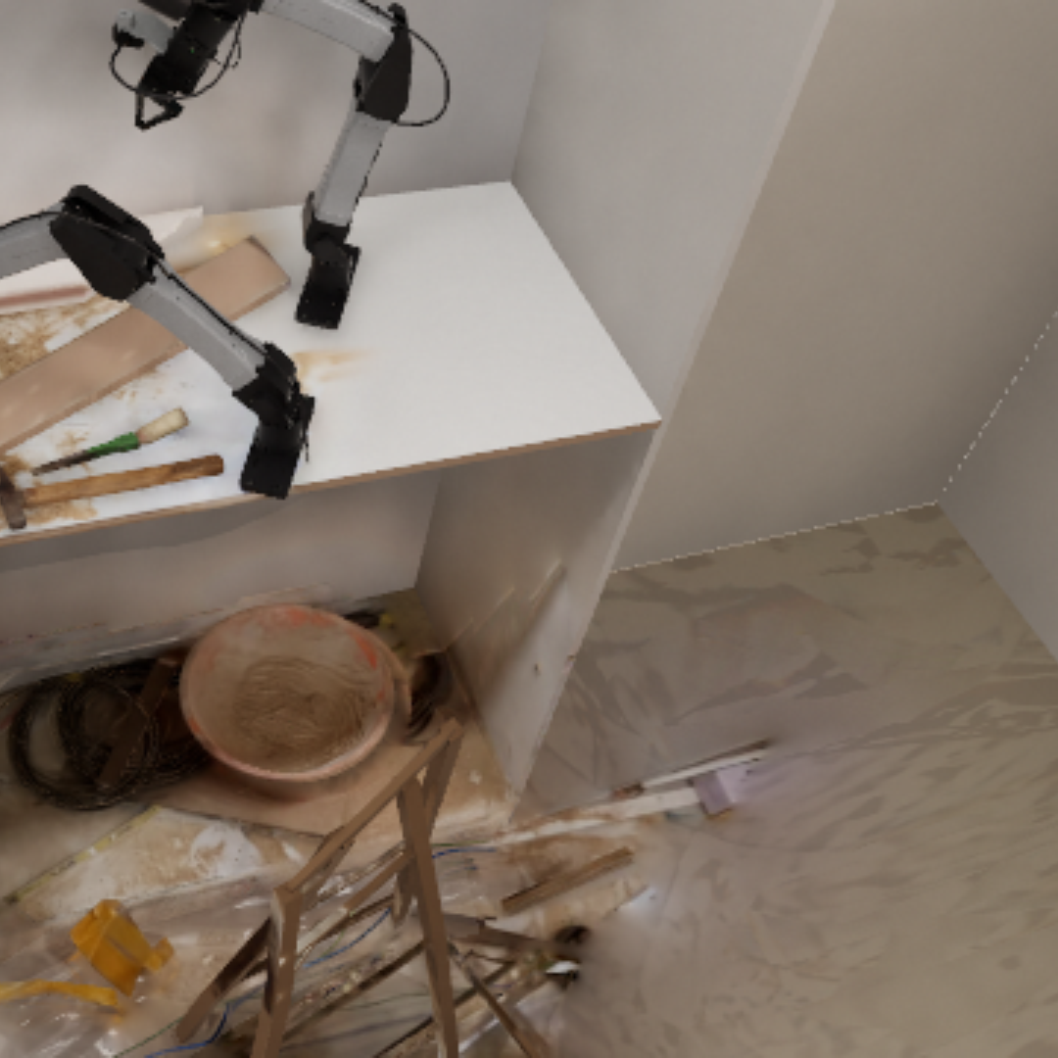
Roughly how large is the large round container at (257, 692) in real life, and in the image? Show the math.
Physical size ≈ 44.6 cm
Opposite edges: (179, 692), (393, 692)
Size in pixels = 393 - 179 = 214 px
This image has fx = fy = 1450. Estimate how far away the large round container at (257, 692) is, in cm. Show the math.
Depth = focal length · physical size / size in pixels = 1450 · 44.6 / 214 = 302.2 cm
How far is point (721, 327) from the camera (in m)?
3.078
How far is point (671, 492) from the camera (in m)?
3.503
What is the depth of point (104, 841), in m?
2.892
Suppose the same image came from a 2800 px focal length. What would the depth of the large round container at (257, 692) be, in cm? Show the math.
Depth = focal length · physical size / size in pixels = 2800 · 44.6 / 214 = 583.6 cm
